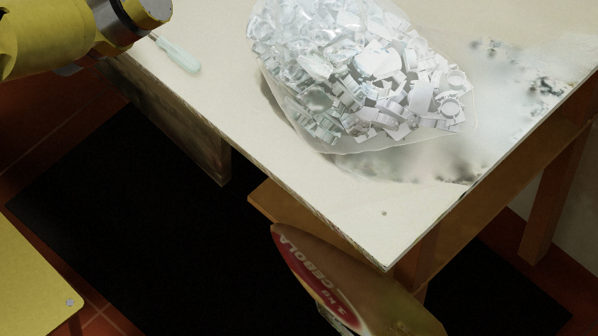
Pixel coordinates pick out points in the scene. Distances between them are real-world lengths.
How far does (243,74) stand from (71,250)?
0.883m

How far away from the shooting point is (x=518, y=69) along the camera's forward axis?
6.884 ft

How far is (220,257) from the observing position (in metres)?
2.856

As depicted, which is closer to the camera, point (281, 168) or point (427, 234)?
point (281, 168)

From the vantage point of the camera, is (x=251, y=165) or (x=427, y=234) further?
(x=251, y=165)

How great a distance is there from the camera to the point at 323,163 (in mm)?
2015

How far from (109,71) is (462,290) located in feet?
2.920

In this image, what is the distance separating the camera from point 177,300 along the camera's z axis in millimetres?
2809

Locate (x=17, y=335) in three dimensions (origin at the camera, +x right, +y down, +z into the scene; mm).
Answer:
(-432, 257, 2459)

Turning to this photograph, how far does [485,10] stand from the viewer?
2146mm

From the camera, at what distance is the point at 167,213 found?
289.8 centimetres

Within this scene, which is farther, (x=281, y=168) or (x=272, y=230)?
(x=272, y=230)

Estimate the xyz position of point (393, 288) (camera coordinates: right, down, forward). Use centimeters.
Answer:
(13.2, 16.9, 225.4)

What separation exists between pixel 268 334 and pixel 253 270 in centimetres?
12.8

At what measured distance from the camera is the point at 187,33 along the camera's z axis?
83.11 inches

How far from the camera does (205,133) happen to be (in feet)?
6.976

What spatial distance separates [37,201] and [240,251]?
0.383 metres
